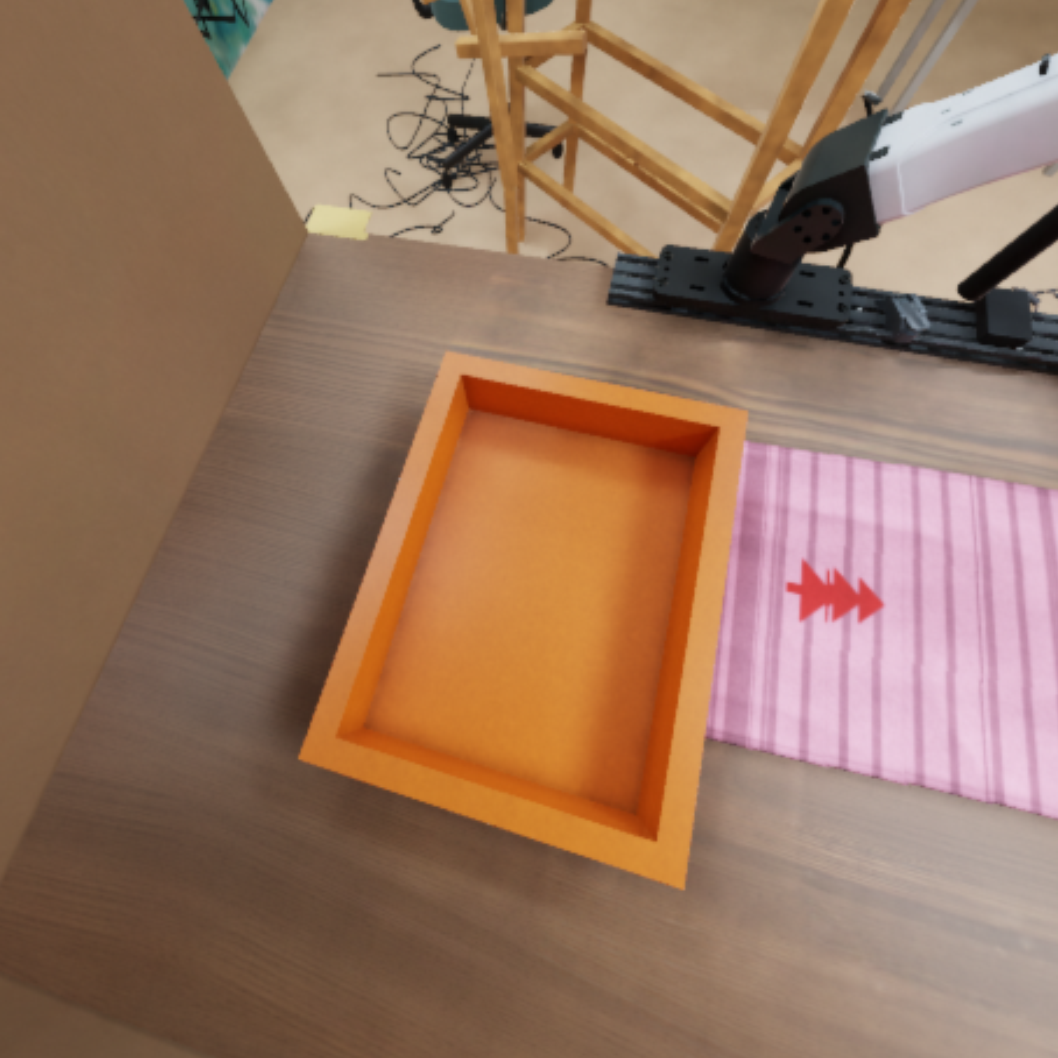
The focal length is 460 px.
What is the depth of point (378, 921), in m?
0.369
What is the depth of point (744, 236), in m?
0.448
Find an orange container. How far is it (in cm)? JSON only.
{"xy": [551, 499], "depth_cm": 46.5}
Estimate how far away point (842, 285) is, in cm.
48.9
